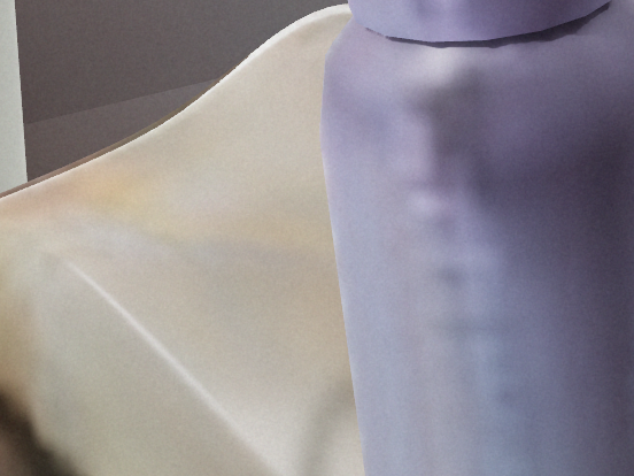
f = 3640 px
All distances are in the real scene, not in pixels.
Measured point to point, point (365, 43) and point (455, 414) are 5 centimetres apart.
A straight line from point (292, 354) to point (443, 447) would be 11 centimetres long.
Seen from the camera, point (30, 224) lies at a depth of 59 centimetres.
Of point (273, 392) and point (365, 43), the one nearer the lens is point (365, 43).
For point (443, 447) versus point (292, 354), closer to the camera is point (443, 447).
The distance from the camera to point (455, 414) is 46 centimetres.
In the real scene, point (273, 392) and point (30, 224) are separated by 5 centimetres, point to point.
